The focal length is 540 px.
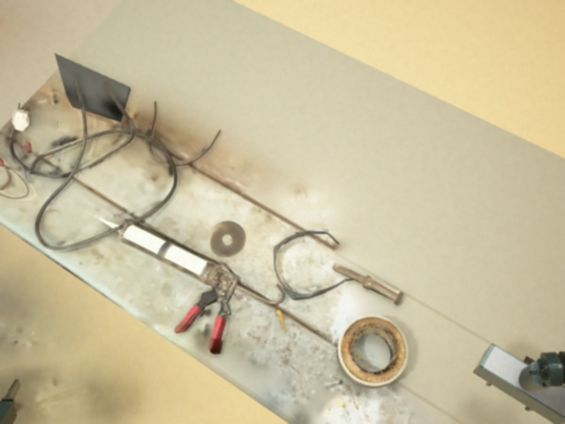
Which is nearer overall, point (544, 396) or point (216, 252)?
point (544, 396)

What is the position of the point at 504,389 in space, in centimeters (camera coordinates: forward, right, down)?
(92.6, 37.8, 30.3)

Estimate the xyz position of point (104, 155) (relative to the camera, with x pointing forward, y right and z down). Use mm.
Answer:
(1393, -456, -146)

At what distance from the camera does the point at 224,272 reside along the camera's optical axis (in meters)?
1.234

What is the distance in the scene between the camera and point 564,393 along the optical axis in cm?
85.2

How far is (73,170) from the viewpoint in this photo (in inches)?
53.49

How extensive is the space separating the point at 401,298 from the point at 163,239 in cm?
55.4

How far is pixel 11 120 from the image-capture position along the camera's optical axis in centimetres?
142.3

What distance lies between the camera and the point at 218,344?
117.7 cm

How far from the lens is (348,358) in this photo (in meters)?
1.079

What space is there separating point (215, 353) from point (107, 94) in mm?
747

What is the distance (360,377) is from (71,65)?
3.588 ft

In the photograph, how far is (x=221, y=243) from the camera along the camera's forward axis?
4.246 ft

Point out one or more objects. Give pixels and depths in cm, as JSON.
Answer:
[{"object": "dark cables", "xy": [77, 164], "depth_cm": 136.1}, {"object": "caulking gun", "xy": [225, 279], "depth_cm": 122.1}, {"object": "clear safety glasses", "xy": [278, 256], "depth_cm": 125.8}, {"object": "grinding disc", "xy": [230, 226], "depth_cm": 130.9}, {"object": "brown metal rod", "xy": [393, 293], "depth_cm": 120.4}, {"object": "brown hollow cylinder", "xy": [375, 379], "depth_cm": 106.1}]

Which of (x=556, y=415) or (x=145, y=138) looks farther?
(x=145, y=138)

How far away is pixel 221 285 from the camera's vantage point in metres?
1.229

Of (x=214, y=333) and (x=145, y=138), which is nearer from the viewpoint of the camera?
(x=214, y=333)

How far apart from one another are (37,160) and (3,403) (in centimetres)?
58.4
